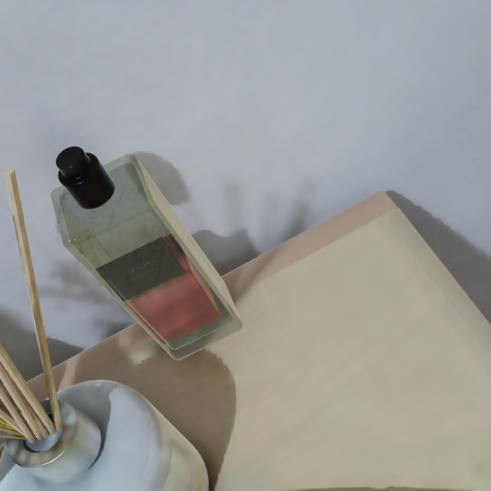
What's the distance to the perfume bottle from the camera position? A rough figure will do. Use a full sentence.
The perfume bottle lies at roughly 35 cm from the camera.

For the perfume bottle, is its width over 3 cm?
Yes.

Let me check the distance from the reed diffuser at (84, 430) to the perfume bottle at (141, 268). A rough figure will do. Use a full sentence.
The straight-line distance between the reed diffuser at (84, 430) and the perfume bottle at (141, 268) is 8 cm.

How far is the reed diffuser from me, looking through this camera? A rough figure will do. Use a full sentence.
The distance between the lens and the reed diffuser is 29 cm.

